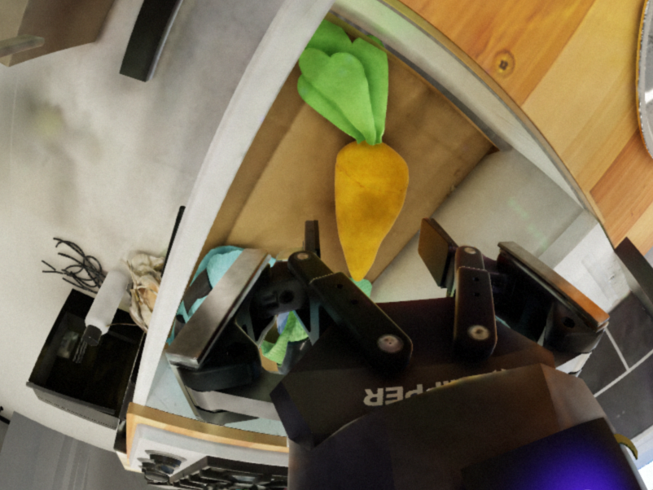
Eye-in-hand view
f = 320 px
- Depth to the carrot plushie at pixel column 350, row 94, please. Measure in centimetres. Round it.
= 14
- Tell me the distance from the viewpoint to the surface at column 563, row 308. Measure in centimetres. Round it.
= 9
- Pick the nearer of the silver pot lid at pixel column 644, row 139 and the light grey cylinder at pixel column 106, row 305.
= silver pot lid
- Would the surface at column 481, row 140 be farther from the viewpoint than the black cables at pixel column 71, row 273?
= no
- For the surface at column 207, row 159 and the surface at column 114, row 32, which is farther from the camera?
= surface at column 114, row 32
- Verify: the surface at column 9, row 293 has smaller depth from the camera than the surface at column 50, row 338.
= no
- The surface at column 214, row 11 — depth in centimetres? Round it.
= 46
- Calculate the distance from the light grey cylinder at pixel column 106, row 305 to the silver pot lid at pixel column 644, row 139. Measure in centimetres. Round it.
= 102
